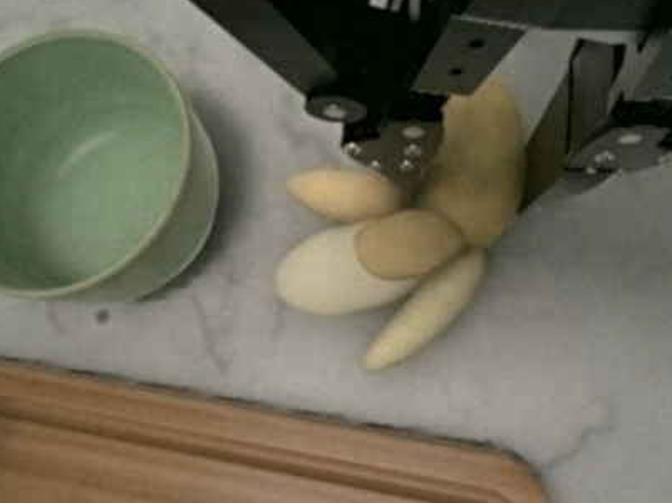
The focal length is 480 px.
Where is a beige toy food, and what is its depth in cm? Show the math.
Position in the image: (448, 208)
Opposite edges: (285, 302), (524, 177)
Size in pixels = sqrt((524 - 285)^2 + (302 - 177)^2) = 270 px
Actual size ≈ 10.3 cm
Depth = focal length * actual size / size in pixels = 480 * 10.3 / 270 = 18.3 cm
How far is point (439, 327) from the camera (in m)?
0.19
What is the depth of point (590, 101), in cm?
12.1
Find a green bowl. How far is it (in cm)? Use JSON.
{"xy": [104, 222], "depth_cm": 24.1}
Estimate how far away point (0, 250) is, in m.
0.22
